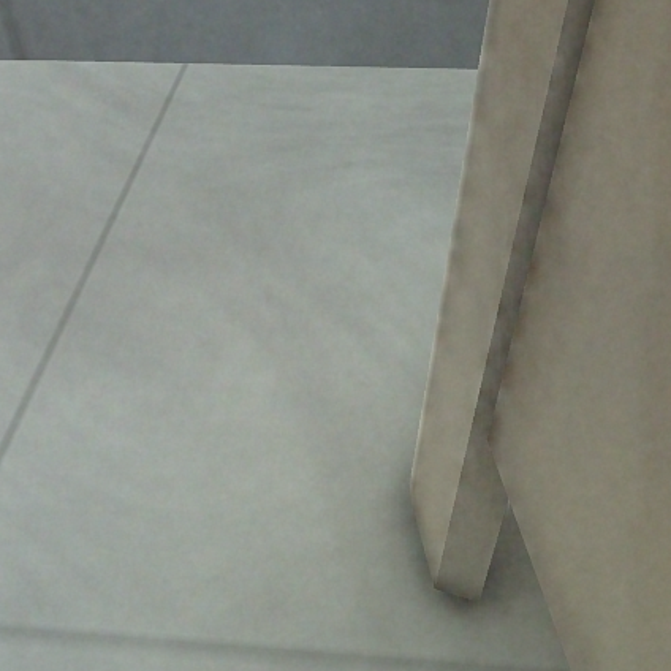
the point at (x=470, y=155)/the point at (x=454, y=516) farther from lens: point at (x=454, y=516)
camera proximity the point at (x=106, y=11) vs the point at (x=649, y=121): point at (x=649, y=121)
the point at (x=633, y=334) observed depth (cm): 15
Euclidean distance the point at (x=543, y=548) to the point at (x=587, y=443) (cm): 4
